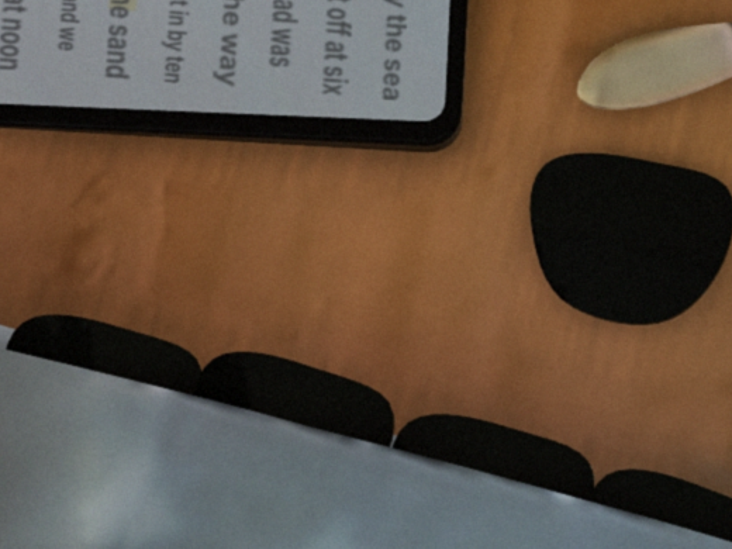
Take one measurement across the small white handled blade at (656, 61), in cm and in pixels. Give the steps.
Physical size ≈ 2.0 cm
Opposite edges: (647, 33), (669, 100)
Size in pixels = √((669 - 647)² + (100 - 33)²) = 71 px
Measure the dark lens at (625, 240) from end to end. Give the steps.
Physical size ≈ 5.5 cm
Opposite edges: (530, 221), (724, 260)
Size in pixels = √((724 - 530)² + (260 - 221)²) = 198 px
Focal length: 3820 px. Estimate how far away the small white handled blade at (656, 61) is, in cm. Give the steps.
Depth = focal length × physical size / size in pixels = 3820 × 2.0 / 71 = 107.6 cm
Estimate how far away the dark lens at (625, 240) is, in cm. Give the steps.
Depth = focal length × physical size / size in pixels = 3820 × 5.5 / 198 = 106.1 cm
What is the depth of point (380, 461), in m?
0.99
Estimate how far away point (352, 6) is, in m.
1.08
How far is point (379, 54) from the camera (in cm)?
107.9
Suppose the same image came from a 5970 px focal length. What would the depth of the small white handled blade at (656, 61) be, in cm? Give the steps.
Depth = focal length × physical size / size in pixels = 5970 × 2.0 / 71 = 168.2 cm
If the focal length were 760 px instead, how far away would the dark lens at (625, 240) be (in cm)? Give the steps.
Depth = focal length × physical size / size in pixels = 760 × 5.5 / 198 = 21.1 cm
